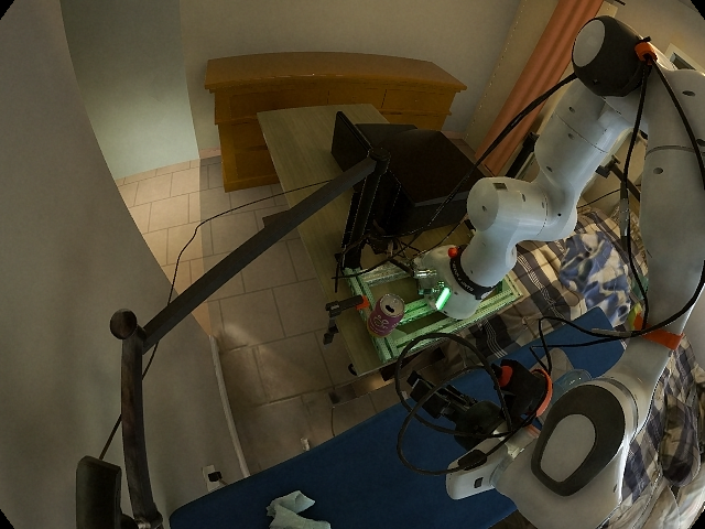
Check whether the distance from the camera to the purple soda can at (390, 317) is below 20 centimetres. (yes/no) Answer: No
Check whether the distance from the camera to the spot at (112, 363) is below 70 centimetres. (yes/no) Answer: Yes
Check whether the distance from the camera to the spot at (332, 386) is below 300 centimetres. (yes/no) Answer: Yes
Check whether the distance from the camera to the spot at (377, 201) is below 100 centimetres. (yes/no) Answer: Yes
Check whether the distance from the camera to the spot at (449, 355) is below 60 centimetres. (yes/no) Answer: No
